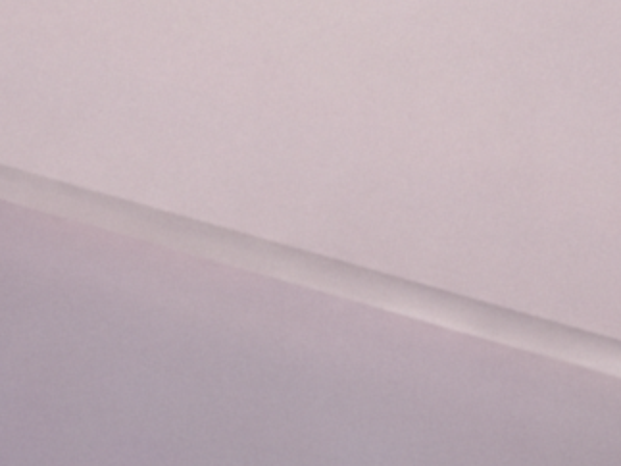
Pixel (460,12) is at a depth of 12.4 in.
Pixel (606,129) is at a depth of 11.9 in.
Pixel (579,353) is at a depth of 11.4 in.
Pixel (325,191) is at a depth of 11.6 in.
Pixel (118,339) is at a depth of 11.6 in.
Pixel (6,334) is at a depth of 11.6 in.
